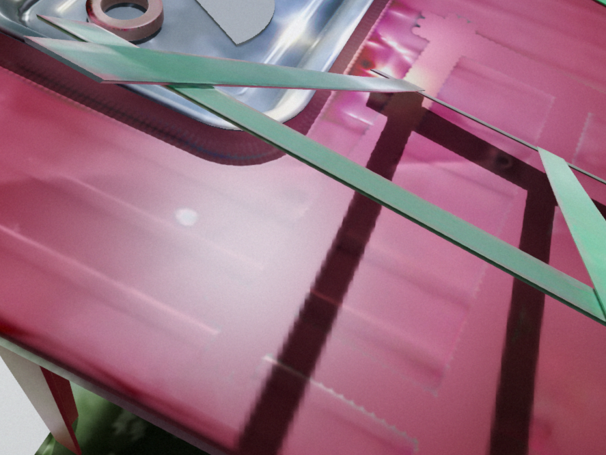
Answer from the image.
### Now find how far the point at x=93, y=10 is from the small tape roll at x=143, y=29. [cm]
Around 3.2 cm.

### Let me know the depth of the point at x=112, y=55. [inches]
The point at x=112, y=55 sits about 3.9 in away.

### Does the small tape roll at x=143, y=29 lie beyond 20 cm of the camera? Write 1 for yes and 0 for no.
1

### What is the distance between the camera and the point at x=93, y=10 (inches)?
Approximately 13.2 in.

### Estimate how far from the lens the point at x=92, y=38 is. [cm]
I'd say 10.8 cm.

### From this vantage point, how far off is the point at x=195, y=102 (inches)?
That's 3.9 in.

